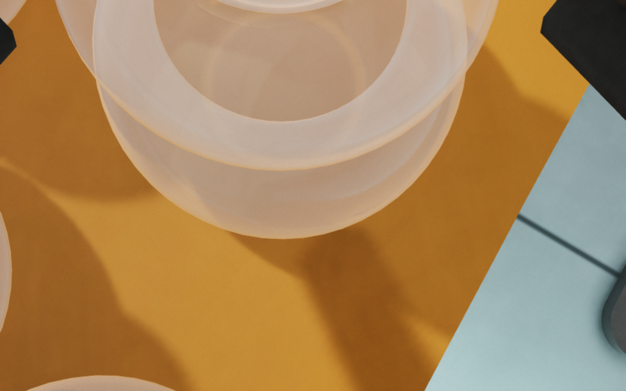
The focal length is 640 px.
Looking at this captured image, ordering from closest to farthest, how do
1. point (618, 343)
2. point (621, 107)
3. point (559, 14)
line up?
point (621, 107) < point (559, 14) < point (618, 343)

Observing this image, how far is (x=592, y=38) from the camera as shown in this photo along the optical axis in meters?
0.10

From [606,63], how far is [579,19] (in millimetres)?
14

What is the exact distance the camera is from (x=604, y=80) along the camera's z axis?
0.09 meters

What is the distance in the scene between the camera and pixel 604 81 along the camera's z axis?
9.2 centimetres

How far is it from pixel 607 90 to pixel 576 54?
12 millimetres

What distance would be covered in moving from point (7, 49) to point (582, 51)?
0.303 feet

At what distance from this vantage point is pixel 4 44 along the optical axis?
10.6 centimetres

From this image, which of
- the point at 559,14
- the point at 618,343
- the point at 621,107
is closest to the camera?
the point at 621,107

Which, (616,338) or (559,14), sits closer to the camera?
(559,14)

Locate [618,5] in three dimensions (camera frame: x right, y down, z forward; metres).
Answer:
(0.045, -0.028, 0.096)

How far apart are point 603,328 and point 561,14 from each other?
453 millimetres

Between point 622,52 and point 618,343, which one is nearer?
point 622,52

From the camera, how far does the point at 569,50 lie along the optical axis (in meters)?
0.10

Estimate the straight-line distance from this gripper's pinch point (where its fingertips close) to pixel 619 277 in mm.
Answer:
467

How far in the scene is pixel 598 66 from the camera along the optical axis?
0.308 feet

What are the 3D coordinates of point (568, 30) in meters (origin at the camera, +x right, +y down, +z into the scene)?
(0.041, -0.027, 0.104)

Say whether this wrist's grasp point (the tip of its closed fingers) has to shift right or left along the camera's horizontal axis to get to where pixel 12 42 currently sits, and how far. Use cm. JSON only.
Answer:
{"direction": "left", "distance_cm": 4.5}

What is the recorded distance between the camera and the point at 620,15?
9.4cm

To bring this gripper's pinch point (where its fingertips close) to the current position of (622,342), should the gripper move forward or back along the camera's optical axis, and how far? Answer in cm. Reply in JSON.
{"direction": "forward", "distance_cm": 36.5}

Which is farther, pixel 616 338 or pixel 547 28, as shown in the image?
pixel 616 338

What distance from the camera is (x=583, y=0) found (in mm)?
104

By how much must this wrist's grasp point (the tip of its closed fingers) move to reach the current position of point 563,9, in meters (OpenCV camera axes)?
(0.048, 0.015, -0.014)

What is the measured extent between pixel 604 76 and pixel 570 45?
1.3cm

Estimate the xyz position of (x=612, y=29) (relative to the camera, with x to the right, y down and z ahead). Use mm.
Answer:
(44, -24, 95)

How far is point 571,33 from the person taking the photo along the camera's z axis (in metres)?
0.10
